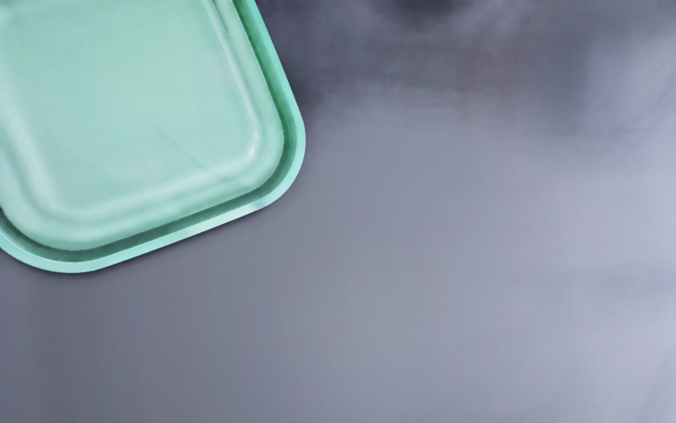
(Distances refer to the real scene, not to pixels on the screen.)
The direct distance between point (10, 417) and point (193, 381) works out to 44 mm.
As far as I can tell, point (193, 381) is 164 mm from the camera.
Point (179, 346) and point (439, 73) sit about 127 mm from each other.
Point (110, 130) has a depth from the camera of 165 mm.
